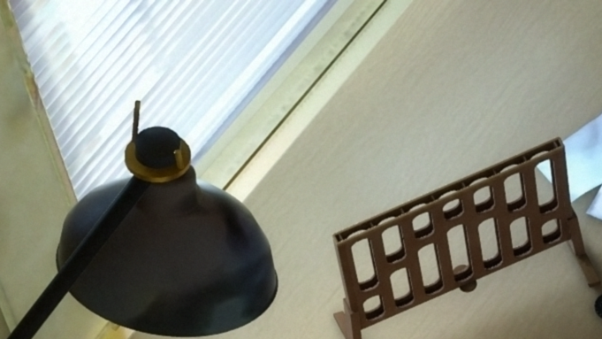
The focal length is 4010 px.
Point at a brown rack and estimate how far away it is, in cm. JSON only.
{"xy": [565, 214], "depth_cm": 432.0}
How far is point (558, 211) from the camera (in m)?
4.309
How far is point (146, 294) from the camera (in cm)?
382.4
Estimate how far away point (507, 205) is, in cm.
428.0
